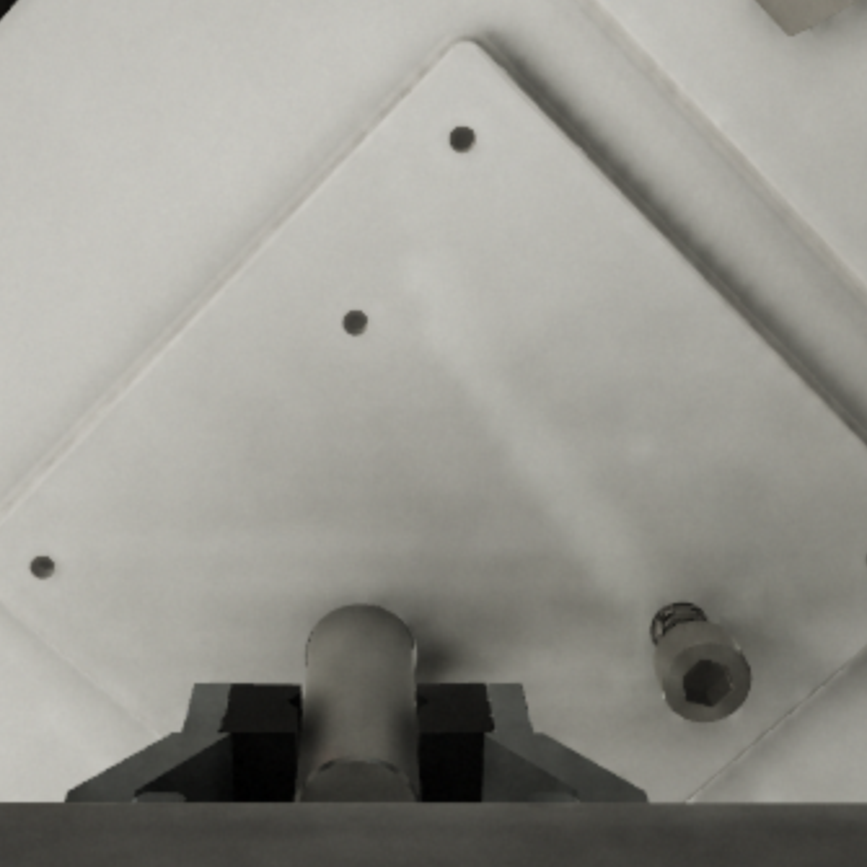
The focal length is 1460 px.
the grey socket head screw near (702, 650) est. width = 0.013 metres
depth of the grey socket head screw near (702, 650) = 0.207 metres
